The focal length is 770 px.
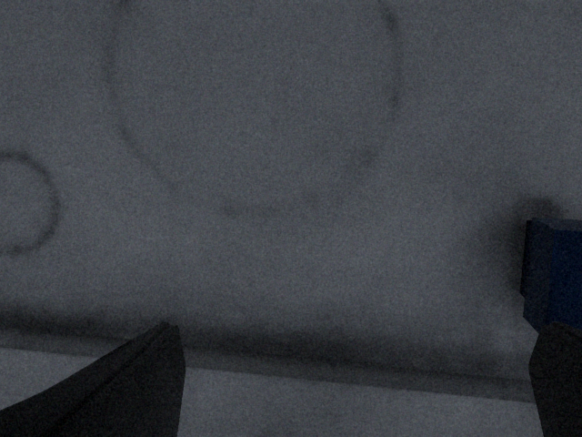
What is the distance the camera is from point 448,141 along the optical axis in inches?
6.53

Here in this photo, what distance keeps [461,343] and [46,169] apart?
0.099 m

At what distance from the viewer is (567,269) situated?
142 millimetres

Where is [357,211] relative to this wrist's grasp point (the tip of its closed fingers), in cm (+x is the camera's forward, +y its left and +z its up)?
(5.1, -0.4, 2.0)

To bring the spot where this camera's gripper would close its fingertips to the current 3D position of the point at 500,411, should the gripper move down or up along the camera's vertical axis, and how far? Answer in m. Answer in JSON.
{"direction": "down", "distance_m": 0.021}

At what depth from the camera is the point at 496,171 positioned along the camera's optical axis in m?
0.166

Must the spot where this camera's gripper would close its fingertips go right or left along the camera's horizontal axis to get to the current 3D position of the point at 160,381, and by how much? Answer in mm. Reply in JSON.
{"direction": "left", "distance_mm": 27}

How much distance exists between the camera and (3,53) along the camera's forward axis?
0.167 meters

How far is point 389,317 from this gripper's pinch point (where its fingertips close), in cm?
5.6

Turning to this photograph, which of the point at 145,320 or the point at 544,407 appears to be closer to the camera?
the point at 544,407

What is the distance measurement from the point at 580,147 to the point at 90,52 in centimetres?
10.7

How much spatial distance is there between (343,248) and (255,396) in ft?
0.121

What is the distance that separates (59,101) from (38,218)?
0.026m

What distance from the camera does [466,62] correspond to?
0.163 m

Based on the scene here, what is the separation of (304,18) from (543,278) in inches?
2.84

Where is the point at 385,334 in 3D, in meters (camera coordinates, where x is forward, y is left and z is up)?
(0.173, -0.021, -0.026)

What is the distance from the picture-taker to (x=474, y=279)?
0.558 feet

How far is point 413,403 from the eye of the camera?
16.1cm

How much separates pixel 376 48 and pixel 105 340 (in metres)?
0.087

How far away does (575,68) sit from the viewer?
0.162m

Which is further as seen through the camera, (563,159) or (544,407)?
(563,159)

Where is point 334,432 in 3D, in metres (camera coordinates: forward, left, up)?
(0.162, -0.009, -0.045)

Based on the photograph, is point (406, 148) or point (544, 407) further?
point (406, 148)

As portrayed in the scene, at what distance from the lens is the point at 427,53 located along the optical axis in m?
0.163

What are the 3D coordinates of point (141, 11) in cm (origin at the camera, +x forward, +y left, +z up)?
(16.4, 3.2, 4.4)
